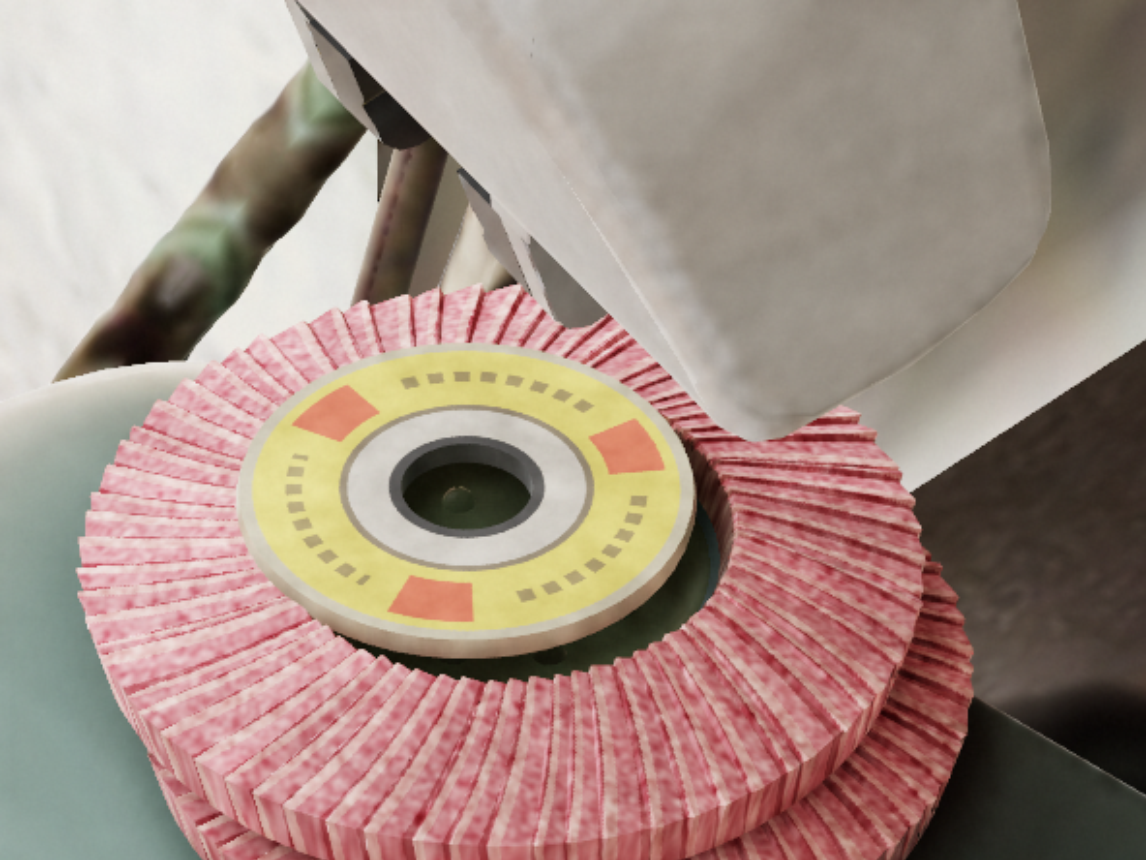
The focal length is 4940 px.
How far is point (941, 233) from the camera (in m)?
0.455
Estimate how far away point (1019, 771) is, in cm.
60.5
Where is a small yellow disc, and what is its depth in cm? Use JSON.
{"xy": [318, 473], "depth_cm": 60.1}
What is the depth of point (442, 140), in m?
0.492
